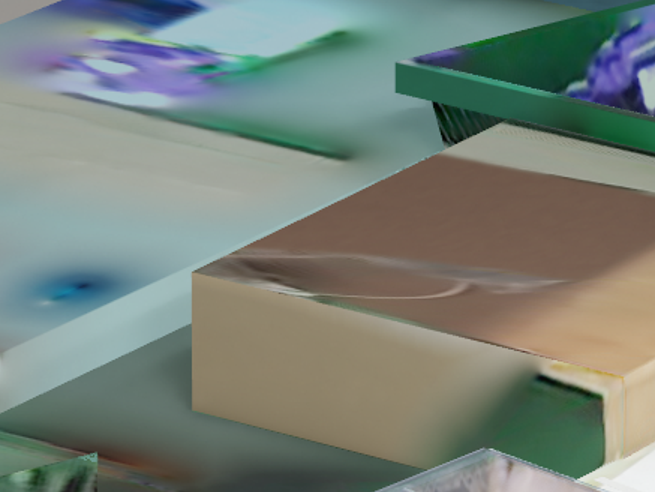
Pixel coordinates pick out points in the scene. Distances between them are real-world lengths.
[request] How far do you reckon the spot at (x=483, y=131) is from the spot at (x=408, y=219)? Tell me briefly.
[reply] Roughly 20 cm in a straight line.
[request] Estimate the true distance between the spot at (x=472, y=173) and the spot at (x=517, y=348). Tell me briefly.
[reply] 36 cm or so.
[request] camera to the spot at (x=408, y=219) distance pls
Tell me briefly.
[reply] The camera is 419 cm from the spot at (x=408, y=219).
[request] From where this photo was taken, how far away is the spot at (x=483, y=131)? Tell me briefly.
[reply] It's roughly 437 cm from the lens.
